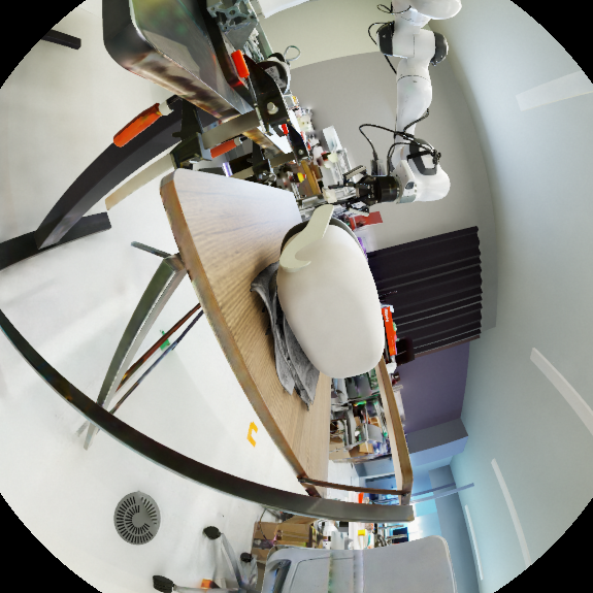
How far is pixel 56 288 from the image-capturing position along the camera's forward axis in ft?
1.657

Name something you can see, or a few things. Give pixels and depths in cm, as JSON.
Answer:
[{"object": "office chair", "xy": [300, 564], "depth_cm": 50.7}, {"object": "headset", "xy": [314, 287], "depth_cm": 21.7}]

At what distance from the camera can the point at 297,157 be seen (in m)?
0.429

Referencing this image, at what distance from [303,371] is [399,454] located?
0.617 feet

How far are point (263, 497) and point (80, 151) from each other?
1207 millimetres

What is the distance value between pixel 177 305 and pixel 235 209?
3.334ft

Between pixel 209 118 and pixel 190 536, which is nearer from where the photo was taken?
pixel 209 118

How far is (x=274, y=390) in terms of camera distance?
0.234 metres

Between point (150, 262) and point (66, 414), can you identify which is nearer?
point (66, 414)

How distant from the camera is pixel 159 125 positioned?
284 millimetres

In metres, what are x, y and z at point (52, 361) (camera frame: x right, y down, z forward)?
(-0.696, 0.191, 0.444)

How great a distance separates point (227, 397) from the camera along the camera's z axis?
1.308 meters

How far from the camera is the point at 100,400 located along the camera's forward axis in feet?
0.876

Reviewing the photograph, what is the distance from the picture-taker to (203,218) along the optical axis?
0.583 feet

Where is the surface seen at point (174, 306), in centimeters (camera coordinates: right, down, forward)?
(-58.1, 5.1, 108.8)

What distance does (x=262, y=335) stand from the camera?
0.240m

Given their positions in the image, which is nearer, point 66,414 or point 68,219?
point 68,219

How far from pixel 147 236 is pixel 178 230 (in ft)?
3.438
